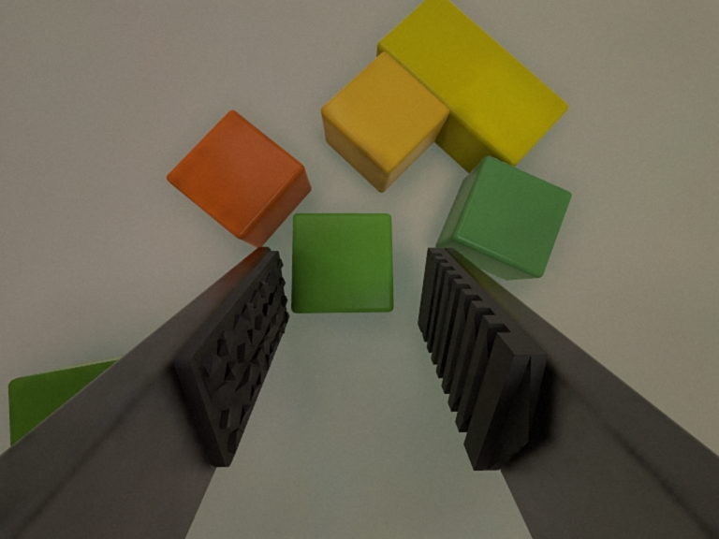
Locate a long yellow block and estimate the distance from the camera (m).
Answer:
(429,49), 0.077 m

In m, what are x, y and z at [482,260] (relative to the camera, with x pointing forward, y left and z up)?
(0.078, -0.039, 0.003)

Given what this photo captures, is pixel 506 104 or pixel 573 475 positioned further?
pixel 506 104

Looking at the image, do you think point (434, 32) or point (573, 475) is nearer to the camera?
point (573, 475)

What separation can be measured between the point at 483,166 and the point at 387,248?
0.127 ft

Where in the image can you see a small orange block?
(213, 175)

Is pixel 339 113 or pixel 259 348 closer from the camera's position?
pixel 259 348

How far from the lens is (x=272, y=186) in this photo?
0.234 ft

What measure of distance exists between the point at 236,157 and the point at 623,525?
9.4 centimetres

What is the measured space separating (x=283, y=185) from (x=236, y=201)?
14mm

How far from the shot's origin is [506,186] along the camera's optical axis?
0.241ft

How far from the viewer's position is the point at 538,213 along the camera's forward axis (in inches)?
2.87

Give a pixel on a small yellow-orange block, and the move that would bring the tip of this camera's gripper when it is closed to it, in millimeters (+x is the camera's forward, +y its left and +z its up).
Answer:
(394,103), offset (6, -11, 55)

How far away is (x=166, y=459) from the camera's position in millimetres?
28

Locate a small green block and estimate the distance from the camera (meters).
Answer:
[361, 259], 0.070 meters

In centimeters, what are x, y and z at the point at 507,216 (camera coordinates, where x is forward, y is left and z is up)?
(7.2, -4.3, 1.5)

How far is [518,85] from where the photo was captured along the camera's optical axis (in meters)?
0.077

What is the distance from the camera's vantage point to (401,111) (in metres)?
0.075

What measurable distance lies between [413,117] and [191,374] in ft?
0.270

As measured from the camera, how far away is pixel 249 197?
0.232 feet

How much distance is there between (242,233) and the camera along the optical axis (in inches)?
2.75
